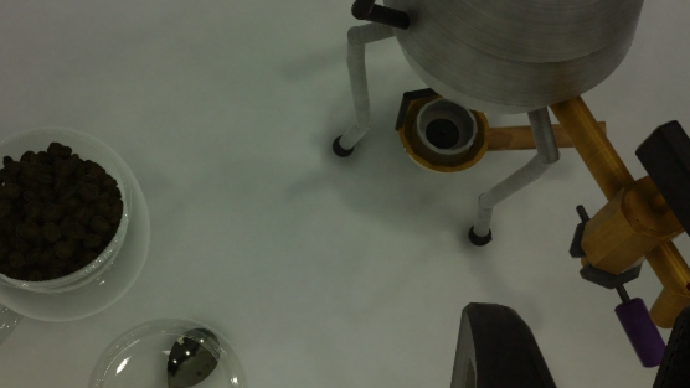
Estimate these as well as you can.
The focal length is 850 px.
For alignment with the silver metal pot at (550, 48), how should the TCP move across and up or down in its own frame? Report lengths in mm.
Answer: right 57 mm, down 19 mm
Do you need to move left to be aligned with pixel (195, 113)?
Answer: yes
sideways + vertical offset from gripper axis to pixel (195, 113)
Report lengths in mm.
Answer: left 103 mm, down 116 mm
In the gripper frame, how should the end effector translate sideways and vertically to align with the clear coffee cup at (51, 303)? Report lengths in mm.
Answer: left 162 mm, down 159 mm
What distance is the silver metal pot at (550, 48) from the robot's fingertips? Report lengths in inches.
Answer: 8.9 in
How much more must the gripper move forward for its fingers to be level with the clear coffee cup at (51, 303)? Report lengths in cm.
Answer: 25.5 cm
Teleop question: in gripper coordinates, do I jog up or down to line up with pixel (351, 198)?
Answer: down
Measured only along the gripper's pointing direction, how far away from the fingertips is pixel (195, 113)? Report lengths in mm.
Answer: 407 mm
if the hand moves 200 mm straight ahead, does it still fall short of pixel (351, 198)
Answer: yes
